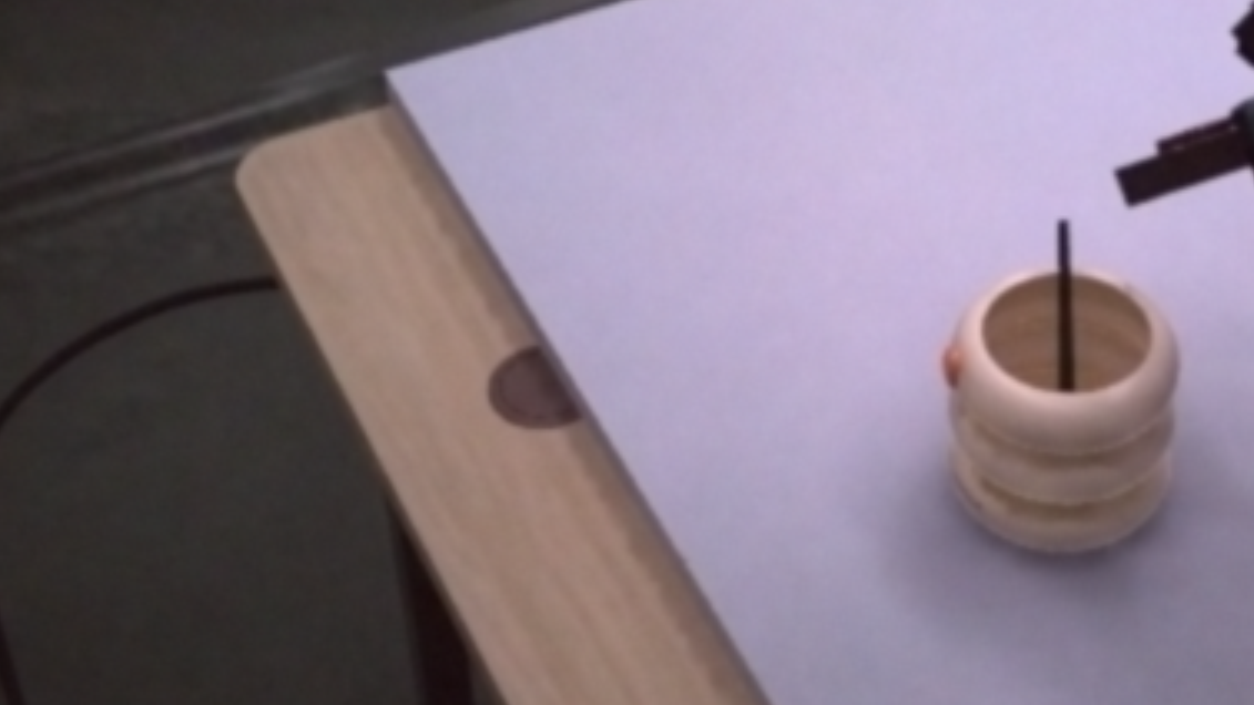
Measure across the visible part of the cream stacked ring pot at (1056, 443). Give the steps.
Actual size ~ 10.4 cm
Edge pixels: (948, 409), (1174, 409)
Size in pixels = 1174 - 948 = 226 px
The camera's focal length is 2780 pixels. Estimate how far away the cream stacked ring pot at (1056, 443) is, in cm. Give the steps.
Distance = focal length * actual size / size in pixels = 2780 * 10.4 / 226 = 127.9 cm
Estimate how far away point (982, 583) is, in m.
1.27
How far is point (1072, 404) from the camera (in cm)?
122.7
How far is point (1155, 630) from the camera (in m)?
1.25
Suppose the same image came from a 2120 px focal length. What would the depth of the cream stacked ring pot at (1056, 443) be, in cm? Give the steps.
Distance = focal length * actual size / size in pixels = 2120 * 10.4 / 226 = 97.6 cm
